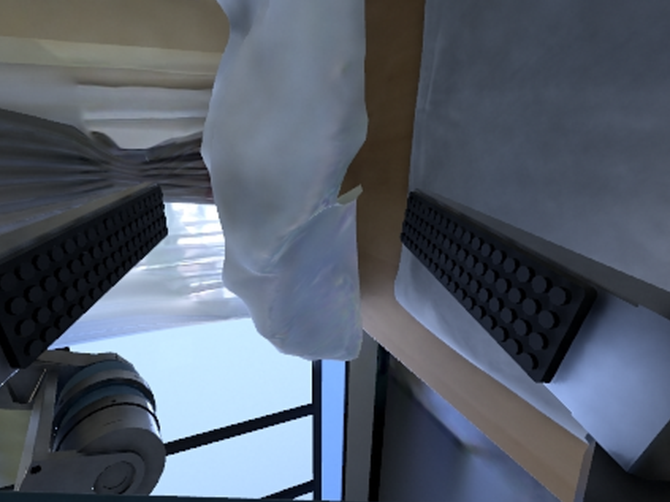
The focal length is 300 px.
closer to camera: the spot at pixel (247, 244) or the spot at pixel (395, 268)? the spot at pixel (247, 244)
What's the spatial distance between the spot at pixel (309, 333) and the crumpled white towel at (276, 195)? 4.4 inches
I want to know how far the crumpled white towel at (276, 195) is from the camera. 3.7 inches
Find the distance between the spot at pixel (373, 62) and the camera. 13.5 inches
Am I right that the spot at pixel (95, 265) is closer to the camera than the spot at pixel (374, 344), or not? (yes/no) yes
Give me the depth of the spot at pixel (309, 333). 7.2 inches
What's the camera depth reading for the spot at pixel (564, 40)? 7.3 inches
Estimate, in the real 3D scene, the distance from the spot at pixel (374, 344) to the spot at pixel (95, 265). 67.3 inches
